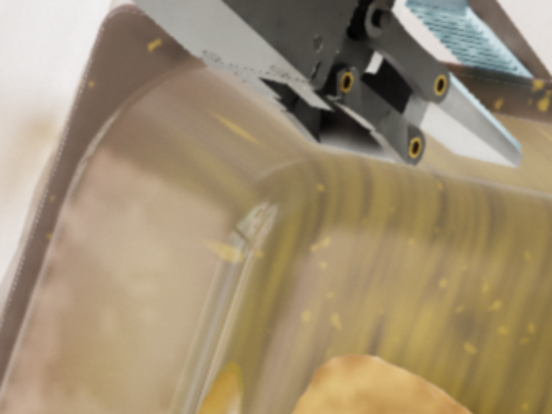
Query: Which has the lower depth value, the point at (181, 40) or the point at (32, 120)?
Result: The point at (181, 40).
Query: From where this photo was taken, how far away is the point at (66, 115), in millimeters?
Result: ~1103 millimeters.
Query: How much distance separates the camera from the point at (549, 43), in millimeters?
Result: ~1073 millimeters.
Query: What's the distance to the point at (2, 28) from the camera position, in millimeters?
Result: ~1025 millimeters.
